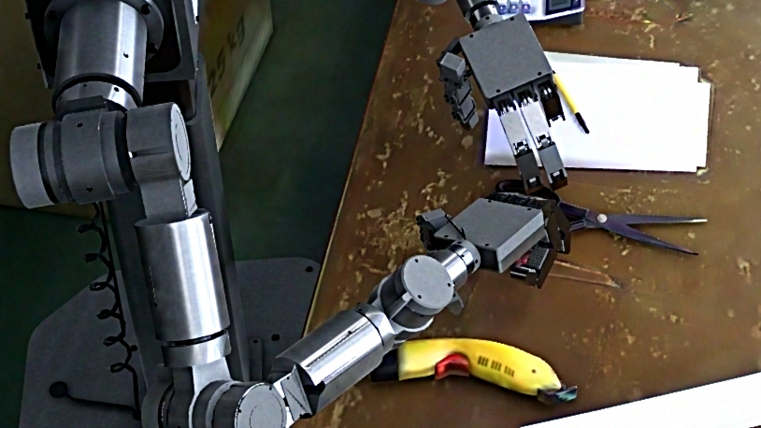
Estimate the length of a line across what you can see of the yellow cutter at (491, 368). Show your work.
True size ≈ 19.8 cm
Endpoints: (396, 352), (557, 379)
Apparent size = √((557 − 396)² + (379 − 352)²) = 163 px
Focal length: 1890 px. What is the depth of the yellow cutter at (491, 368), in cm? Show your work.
Distance = focal length × true size ÷ apparent size = 1890 × 19.8 ÷ 163 = 229.6 cm
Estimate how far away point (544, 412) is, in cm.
227.7
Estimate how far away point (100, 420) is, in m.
2.823
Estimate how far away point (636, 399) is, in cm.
229.0
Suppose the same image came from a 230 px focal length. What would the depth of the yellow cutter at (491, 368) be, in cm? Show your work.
Distance = focal length × true size ÷ apparent size = 230 × 19.8 ÷ 163 = 27.9 cm
